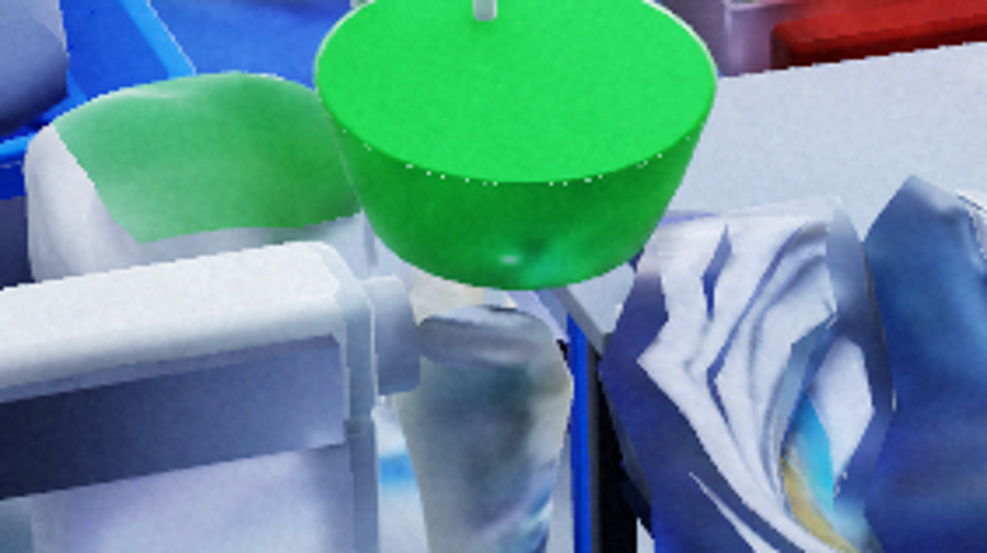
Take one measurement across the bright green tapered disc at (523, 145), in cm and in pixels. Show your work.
Physical size ≈ 20.3 cm
Edge pixels: (336, 145), (696, 145)
Size in pixels = 696 - 336 = 360 px
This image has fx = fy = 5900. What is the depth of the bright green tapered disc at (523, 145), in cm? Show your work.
Depth = focal length * physical size / size in pixels = 5900 * 20.3 / 360 = 332.7 cm
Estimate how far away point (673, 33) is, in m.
3.410
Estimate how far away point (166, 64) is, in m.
4.361
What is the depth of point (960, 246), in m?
3.626
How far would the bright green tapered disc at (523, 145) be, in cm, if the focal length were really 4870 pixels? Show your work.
Depth = focal length * physical size / size in pixels = 4870 * 20.3 / 360 = 274.6 cm
